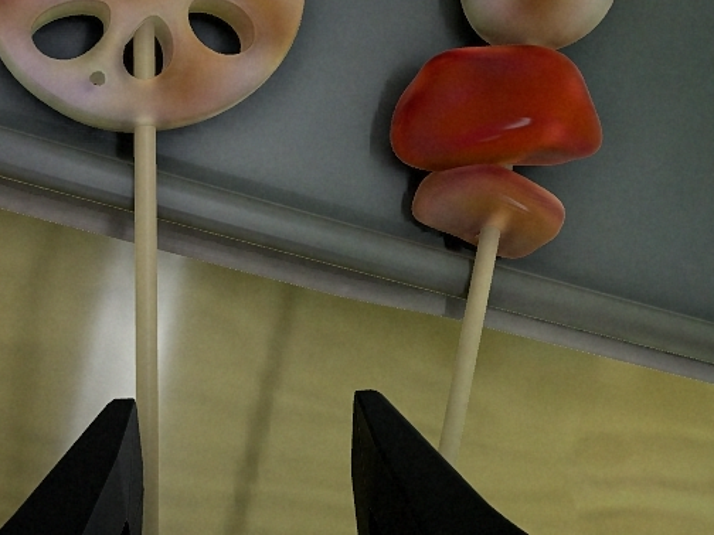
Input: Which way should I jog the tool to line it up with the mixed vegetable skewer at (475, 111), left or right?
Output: Right, judging by the image.
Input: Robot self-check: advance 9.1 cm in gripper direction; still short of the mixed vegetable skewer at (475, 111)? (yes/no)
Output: No
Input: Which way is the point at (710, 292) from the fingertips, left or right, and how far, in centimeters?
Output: 10.4 cm to the right to line up with the point at (710, 292).
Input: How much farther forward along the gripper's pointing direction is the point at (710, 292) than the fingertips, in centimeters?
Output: That'd be 7.4 cm.
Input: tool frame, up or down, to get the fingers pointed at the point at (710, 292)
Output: To aim directly at the point at (710, 292), the end effector must shift, in its own frame, down.
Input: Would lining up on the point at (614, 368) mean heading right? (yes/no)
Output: Yes
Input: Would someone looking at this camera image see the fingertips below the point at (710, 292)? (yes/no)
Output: Yes.
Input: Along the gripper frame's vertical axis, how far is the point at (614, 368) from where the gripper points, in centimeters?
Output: The gripper's vertical error to the point at (614, 368), expressed in its own frame, is 9.0 cm down.
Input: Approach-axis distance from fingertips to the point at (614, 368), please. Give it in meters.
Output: Around 0.119 m to go.
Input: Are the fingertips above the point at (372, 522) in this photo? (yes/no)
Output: Yes.
